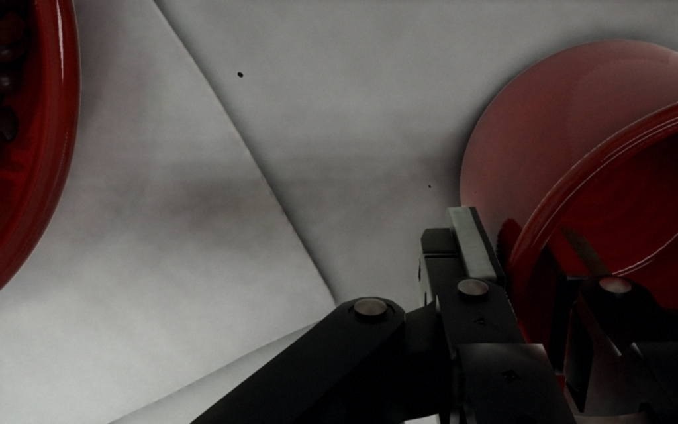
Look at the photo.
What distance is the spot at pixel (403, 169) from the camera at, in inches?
approx. 8.4 in
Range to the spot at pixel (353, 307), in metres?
approx. 0.122 m
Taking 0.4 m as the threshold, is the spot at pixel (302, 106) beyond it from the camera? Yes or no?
no
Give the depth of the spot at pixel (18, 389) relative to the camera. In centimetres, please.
approx. 23.9 cm
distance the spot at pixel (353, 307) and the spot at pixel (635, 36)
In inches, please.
approx. 5.0 in
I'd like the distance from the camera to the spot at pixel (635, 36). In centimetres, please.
approx. 19.9 cm
